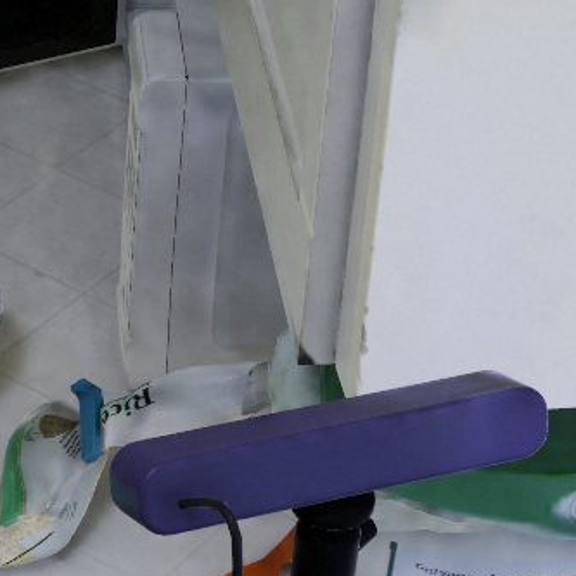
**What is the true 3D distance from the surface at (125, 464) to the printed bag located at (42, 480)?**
About 0.7 m.

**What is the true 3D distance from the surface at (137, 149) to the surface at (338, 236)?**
About 0.5 m.

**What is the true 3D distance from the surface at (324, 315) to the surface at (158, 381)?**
About 0.4 m.

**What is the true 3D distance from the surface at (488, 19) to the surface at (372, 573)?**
About 0.5 m.

